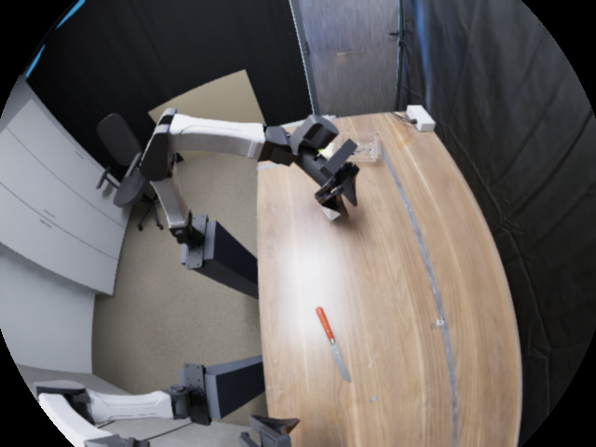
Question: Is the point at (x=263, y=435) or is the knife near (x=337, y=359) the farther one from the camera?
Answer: the knife near (x=337, y=359)

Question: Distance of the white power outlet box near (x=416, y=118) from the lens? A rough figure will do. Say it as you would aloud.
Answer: seventy-two centimetres

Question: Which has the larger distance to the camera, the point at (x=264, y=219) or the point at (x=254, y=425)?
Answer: the point at (x=264, y=219)

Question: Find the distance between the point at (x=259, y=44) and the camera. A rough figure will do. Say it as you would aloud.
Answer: one hundred thirty-three centimetres

